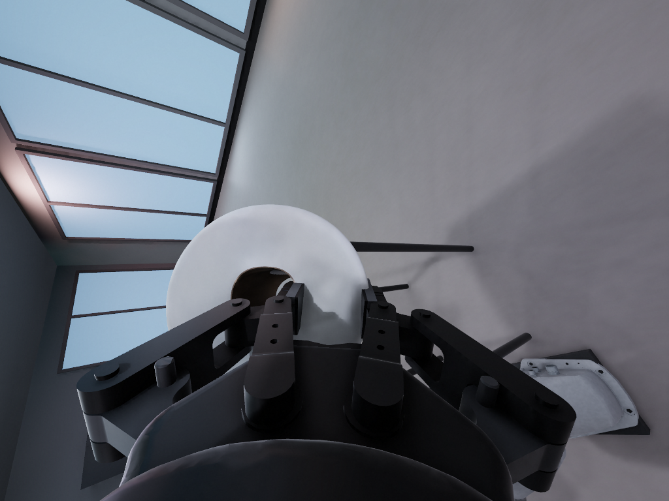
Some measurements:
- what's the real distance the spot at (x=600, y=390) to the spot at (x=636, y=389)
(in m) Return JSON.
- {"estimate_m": 0.086}
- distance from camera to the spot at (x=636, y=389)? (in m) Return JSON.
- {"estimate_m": 0.529}
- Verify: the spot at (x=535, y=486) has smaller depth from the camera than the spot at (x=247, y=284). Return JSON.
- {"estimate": true}
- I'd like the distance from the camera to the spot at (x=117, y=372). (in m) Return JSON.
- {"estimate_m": 0.066}
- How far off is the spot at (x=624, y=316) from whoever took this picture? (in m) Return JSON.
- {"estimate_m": 0.543}
